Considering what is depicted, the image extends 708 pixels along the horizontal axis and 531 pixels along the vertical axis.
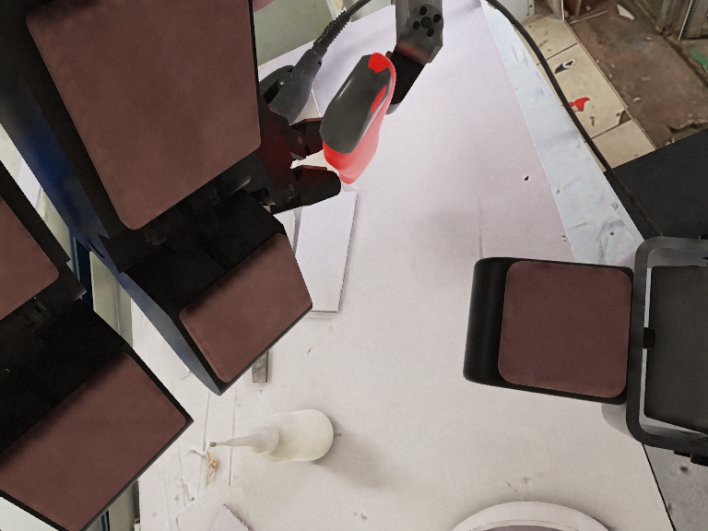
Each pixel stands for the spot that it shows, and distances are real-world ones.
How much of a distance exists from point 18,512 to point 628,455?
2.098ft

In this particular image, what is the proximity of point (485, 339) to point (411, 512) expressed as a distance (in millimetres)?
322

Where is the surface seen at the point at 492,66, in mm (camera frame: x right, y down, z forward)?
(121, -174, 438)

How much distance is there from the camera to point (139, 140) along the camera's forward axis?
0.188ft

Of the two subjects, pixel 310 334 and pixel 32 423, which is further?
pixel 310 334

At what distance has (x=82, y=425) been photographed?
75 mm

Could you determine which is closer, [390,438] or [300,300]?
[300,300]

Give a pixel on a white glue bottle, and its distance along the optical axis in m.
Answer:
(313, 437), 0.374 m

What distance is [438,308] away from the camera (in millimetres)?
400

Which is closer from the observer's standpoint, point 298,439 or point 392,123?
point 298,439

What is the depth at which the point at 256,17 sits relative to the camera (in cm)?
57.0

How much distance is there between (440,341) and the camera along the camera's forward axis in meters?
0.393

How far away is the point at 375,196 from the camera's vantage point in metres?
0.447

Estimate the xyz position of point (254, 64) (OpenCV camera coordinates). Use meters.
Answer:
(-0.014, -0.028, 0.068)

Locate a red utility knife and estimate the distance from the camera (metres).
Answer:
(346, 161), 0.248 metres

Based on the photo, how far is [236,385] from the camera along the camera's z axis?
1.471 ft

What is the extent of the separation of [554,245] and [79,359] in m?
0.361

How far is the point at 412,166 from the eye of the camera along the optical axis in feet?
1.448

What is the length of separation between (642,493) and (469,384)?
126 mm
